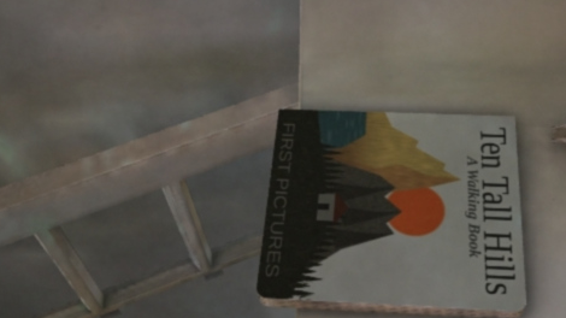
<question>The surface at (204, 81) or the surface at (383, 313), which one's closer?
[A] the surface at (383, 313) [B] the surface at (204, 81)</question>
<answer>[A]</answer>
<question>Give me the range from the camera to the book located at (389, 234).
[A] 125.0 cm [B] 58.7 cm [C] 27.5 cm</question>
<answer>[B]</answer>
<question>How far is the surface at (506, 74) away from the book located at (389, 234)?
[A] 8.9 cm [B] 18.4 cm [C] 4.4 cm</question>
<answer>[B]</answer>
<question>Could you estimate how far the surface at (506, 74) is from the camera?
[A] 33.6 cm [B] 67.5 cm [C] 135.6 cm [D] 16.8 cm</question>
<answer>[B]</answer>
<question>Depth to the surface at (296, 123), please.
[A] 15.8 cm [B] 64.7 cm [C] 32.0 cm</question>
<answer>[B]</answer>
